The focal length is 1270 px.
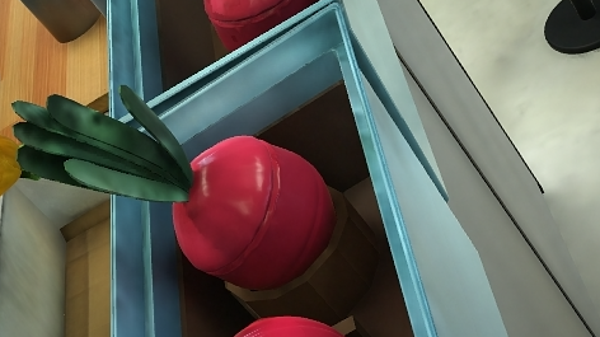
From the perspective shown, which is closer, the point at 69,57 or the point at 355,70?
the point at 355,70

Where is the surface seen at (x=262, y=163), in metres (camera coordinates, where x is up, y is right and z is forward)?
(0.002, -0.012, 0.399)

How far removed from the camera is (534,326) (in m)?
0.779

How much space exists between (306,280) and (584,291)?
85.2cm

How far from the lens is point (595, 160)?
139.8 centimetres

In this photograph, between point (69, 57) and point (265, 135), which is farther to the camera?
point (69, 57)

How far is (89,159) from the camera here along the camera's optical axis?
37.4 cm

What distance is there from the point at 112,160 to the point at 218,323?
0.072 m

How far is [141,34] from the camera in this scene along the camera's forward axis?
522 millimetres

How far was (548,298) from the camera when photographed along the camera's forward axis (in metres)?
0.922

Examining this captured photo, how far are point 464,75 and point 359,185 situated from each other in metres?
0.829

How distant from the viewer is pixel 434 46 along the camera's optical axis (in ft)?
3.755

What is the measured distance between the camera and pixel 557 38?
155.8 centimetres

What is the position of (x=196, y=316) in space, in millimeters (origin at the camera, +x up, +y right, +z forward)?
(-48, -34, 410)

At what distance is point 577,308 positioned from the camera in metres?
1.075

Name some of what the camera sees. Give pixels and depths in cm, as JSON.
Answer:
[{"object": "red radish", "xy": [249, 237], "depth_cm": 39.4}]

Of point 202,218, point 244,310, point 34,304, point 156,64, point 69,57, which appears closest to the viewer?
point 202,218

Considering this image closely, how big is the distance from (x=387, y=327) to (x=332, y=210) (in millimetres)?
42
